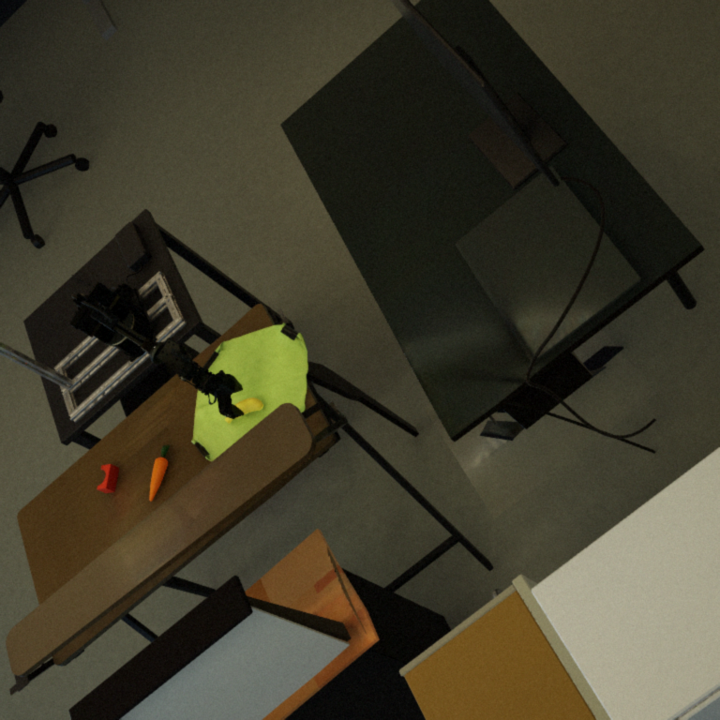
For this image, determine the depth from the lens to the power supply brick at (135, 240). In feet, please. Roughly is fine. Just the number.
9
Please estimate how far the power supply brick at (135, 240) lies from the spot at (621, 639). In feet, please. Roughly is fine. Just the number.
6
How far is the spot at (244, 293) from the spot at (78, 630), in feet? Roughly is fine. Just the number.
4
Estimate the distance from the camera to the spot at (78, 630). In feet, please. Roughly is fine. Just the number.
7
